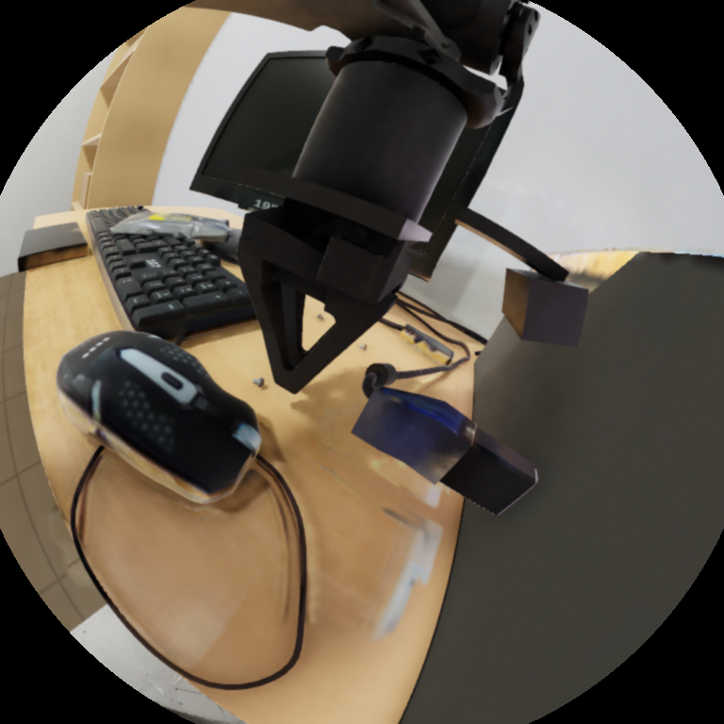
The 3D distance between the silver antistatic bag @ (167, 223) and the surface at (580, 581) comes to 16.6 inches.
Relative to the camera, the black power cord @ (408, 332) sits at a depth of 12.0 inches.
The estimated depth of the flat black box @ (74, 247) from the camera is 6.4 inches.
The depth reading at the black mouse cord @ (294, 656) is 2.0 inches.
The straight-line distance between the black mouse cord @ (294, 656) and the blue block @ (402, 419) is 3.9 inches.
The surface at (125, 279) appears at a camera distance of 6.0 inches.
